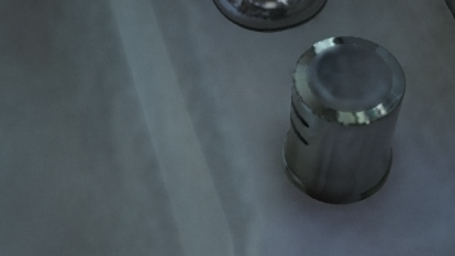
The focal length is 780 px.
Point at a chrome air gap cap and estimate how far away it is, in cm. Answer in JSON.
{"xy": [361, 79], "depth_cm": 28.0}
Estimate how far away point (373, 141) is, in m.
0.286
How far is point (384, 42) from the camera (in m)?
0.360
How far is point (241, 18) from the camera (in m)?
0.356
